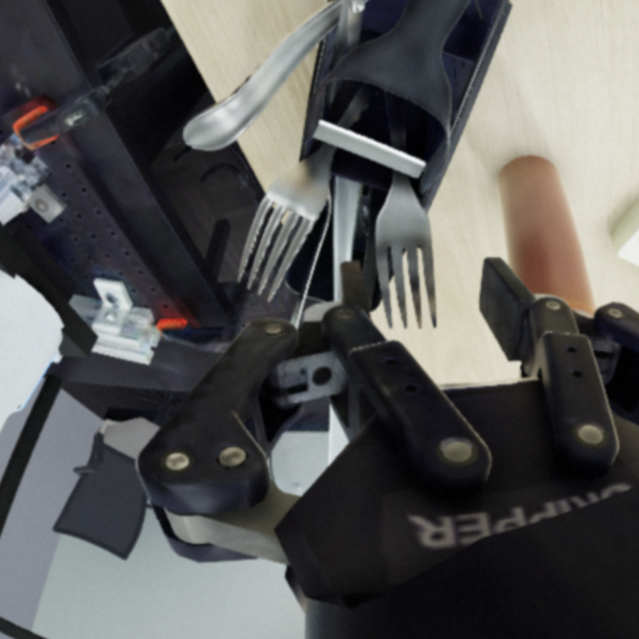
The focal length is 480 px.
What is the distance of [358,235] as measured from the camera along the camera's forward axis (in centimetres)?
29.5

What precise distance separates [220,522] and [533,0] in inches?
11.37

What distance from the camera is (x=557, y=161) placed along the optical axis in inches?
11.53

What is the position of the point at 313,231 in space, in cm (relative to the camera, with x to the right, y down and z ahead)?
(-0.4, -5.8, 31.3)

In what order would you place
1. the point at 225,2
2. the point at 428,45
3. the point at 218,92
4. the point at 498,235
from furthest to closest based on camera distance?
1. the point at 498,235
2. the point at 218,92
3. the point at 225,2
4. the point at 428,45

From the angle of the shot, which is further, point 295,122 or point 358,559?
point 295,122

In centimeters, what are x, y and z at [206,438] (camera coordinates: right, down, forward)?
(-2.1, 2.2, 8.5)

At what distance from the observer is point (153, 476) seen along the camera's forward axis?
0.077 meters

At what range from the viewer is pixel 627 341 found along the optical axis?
10.9 centimetres

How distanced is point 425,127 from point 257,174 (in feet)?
0.495

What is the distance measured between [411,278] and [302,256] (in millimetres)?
117

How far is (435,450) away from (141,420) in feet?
6.757

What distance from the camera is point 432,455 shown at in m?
0.074

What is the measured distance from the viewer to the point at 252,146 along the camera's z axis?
1.093ft

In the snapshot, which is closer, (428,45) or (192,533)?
(192,533)

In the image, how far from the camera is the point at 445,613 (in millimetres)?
39

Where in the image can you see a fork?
(411, 225)

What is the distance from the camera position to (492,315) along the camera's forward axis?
0.156 metres
